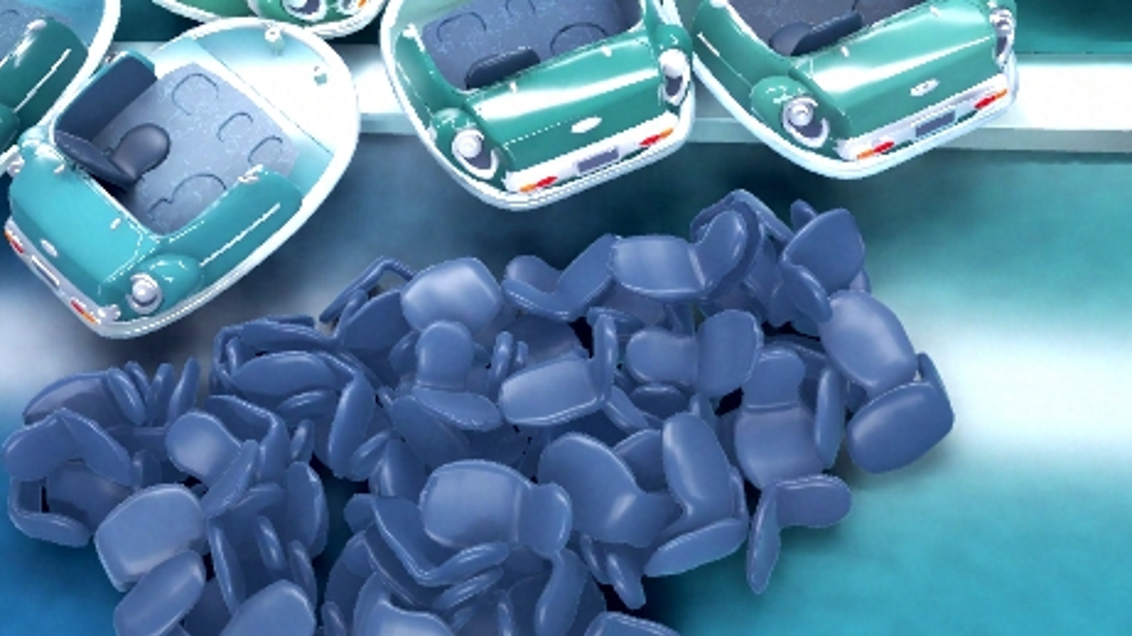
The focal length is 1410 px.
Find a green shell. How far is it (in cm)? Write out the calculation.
Position in the image: (187, 168)
Edge pixels: (47, 284), (318, 36)
Size in the image = √((318 − 47)² + (284 − 36)²) = 367 px
Actual size ≈ 19.4 cm
Depth = focal length × actual size / size in the image = 1410 × 19.4 / 367 = 74.5 cm
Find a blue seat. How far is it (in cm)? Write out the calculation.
Position in the image: (863, 347)
Edge pixels: (839, 291), (890, 387)
Size in the image = √((890 − 839)² + (387 − 291)²) = 109 px
Actual size ≈ 4.9 cm
Depth = focal length × actual size / size in the image = 1410 × 4.9 / 109 = 63.4 cm
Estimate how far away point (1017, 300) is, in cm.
67.3
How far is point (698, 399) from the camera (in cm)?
62.9
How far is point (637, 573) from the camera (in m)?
0.610
